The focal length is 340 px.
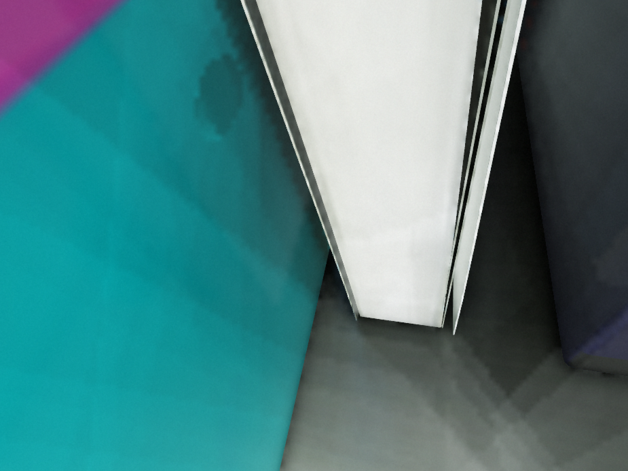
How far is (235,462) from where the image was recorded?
0.239ft

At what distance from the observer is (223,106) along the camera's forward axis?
6.4 centimetres

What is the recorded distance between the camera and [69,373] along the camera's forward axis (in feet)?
0.120

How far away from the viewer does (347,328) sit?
120 mm

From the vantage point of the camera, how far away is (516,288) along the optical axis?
115mm

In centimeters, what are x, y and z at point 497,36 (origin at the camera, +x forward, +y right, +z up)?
(4.3, 2.2, 2.4)

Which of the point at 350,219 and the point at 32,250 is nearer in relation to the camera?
the point at 32,250

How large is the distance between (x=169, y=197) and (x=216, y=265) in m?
0.017

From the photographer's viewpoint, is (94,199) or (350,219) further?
(350,219)

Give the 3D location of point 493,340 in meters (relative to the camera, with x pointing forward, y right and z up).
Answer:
(0.107, 0.056, -0.033)

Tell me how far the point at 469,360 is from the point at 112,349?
0.100 m

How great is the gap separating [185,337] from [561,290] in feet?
0.353

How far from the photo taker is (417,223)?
0.236 ft

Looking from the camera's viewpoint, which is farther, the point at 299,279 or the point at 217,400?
the point at 299,279

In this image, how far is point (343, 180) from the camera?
67mm

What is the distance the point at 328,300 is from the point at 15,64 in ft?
0.362

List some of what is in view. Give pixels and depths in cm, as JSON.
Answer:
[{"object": "white binder", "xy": [405, 140], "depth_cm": 5.6}]

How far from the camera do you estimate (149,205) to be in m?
0.047
